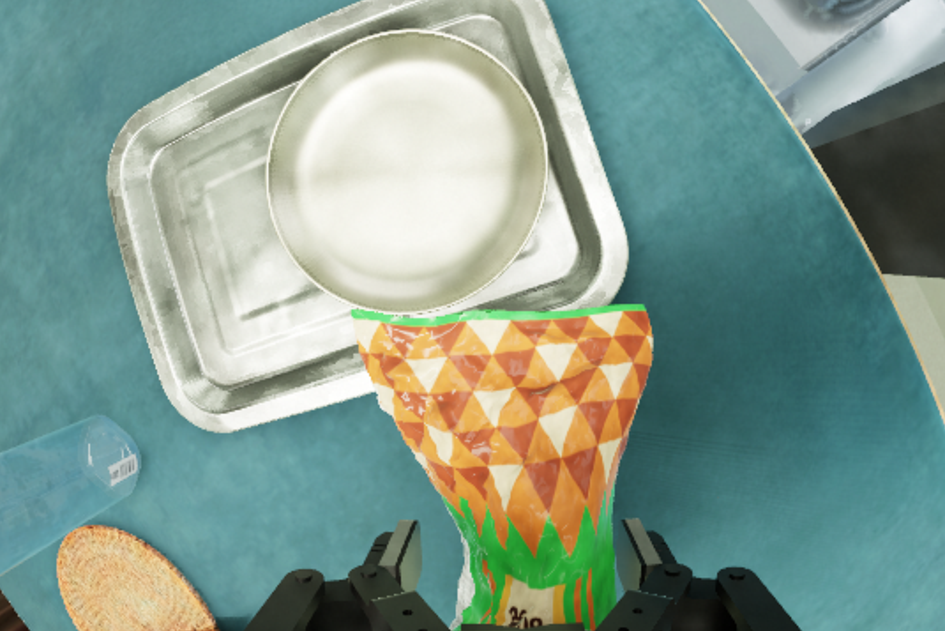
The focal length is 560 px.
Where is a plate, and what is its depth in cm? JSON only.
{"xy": [458, 151], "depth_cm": 26.2}
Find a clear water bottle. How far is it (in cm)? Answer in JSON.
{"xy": [60, 476], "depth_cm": 21.2}
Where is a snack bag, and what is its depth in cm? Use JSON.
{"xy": [525, 386], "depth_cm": 16.0}
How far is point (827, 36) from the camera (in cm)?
39.6
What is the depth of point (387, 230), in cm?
26.5
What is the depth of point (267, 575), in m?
0.28
